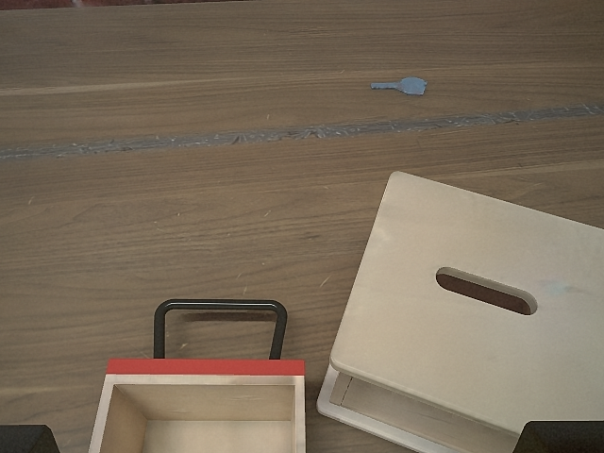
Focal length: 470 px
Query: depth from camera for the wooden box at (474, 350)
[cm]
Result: About 26.2 centimeters
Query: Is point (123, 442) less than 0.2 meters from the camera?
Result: No
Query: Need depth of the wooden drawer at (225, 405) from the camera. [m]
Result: About 0.302 meters
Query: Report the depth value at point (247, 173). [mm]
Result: About 475 millimeters
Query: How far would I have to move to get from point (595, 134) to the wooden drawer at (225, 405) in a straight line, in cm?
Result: About 48.8 centimeters
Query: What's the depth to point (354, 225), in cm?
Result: About 44.4 centimeters
